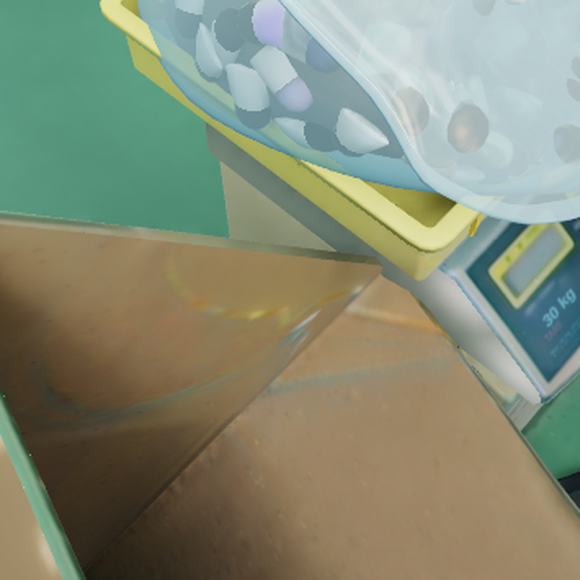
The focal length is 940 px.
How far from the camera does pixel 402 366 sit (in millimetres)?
618

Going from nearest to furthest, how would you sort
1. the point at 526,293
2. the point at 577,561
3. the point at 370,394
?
the point at 577,561 < the point at 526,293 < the point at 370,394

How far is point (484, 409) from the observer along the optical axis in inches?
22.76

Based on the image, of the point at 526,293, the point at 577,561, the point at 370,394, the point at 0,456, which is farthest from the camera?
the point at 370,394

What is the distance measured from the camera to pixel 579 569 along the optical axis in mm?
539

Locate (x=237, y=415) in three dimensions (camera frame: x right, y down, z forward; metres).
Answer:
(-0.040, 0.096, 0.714)

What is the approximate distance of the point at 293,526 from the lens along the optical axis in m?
0.685

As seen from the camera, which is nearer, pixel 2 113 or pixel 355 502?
pixel 355 502

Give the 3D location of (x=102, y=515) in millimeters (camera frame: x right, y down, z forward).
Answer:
(-146, 175, 731)

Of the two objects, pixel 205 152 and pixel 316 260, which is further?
pixel 205 152

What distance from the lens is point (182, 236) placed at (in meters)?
0.476

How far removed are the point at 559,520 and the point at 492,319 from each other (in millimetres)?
123

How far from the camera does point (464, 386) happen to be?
0.587m

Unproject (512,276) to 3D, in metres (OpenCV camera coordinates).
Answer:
(0.136, -0.008, 0.571)

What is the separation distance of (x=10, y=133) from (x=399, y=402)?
2.495 feet

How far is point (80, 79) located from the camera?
1225 mm

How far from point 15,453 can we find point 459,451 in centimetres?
34.2

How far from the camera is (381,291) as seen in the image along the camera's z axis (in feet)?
2.059

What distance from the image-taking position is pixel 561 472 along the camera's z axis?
967 mm

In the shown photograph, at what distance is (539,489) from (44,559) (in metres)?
0.340

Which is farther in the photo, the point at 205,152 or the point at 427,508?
the point at 205,152

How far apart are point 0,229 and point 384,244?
20.9 cm

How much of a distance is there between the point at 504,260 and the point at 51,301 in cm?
27.2
